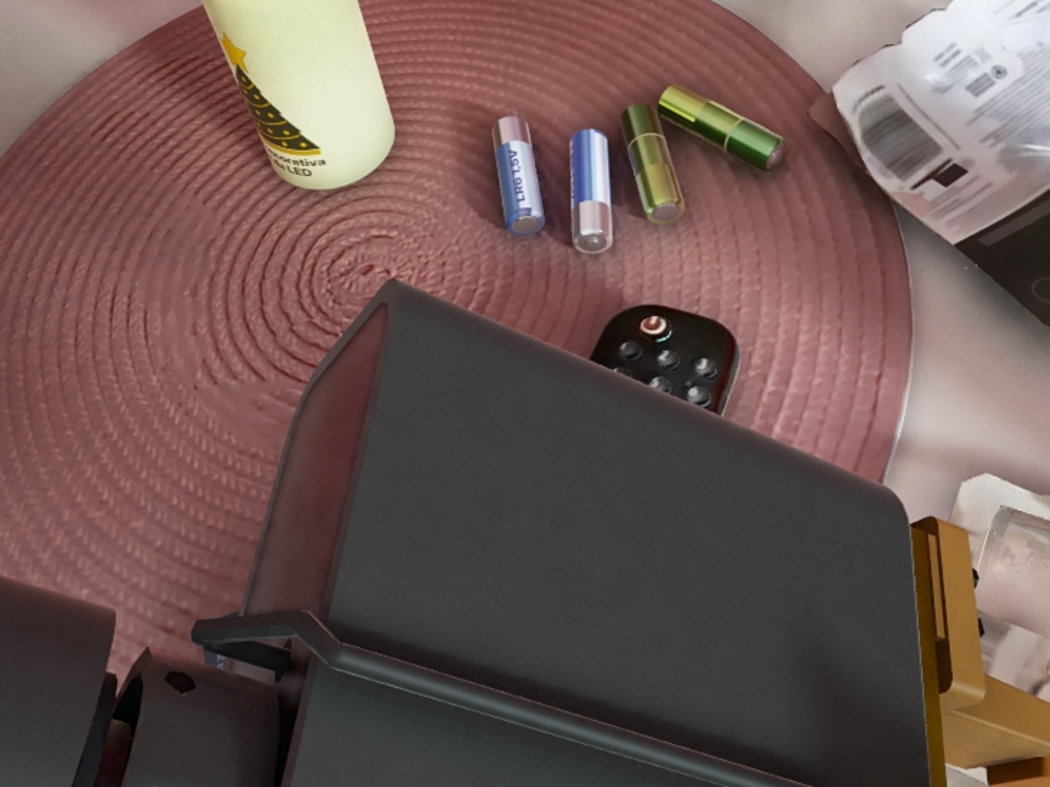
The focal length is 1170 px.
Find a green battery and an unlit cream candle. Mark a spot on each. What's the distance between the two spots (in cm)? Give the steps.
Green battery: pixel (737, 138), depth ≈ 42.6 cm
Unlit cream candle: pixel (324, 67), depth ≈ 41.5 cm
Difference in the image plane ≈ 15.1 cm
Depth difference = 42.6 - 41.5 = 1.1 cm
Total distance = √(difference in the image plane² + depth difference²) = √(15.1² + 1.1²) = 15.1 cm
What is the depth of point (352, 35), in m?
0.419
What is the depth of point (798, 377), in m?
0.376
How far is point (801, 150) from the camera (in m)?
0.433
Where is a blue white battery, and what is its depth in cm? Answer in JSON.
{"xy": [514, 150], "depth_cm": 43.9}
